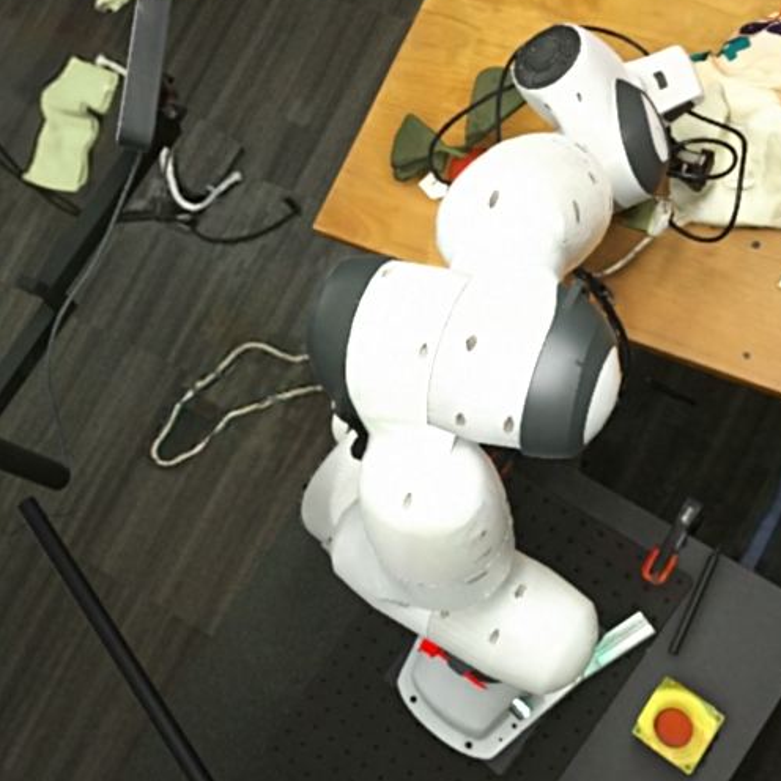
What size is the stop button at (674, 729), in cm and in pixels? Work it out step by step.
Physical span ≈ 7.2 cm
Edge pixels: (659, 752), (697, 696)
Apparent span = √((697 − 659)² + (752 − 696)²) = 68 px
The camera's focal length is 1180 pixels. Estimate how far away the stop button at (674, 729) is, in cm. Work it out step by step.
Depth = focal length × physical span / apparent span = 1180 × 7.2 / 68 = 124.9 cm
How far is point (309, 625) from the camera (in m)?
1.525
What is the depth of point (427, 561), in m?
0.841
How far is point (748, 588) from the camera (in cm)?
133.8
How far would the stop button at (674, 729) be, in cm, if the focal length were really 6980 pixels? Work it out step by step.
Depth = focal length × physical span / apparent span = 6980 × 7.2 / 68 = 739.1 cm
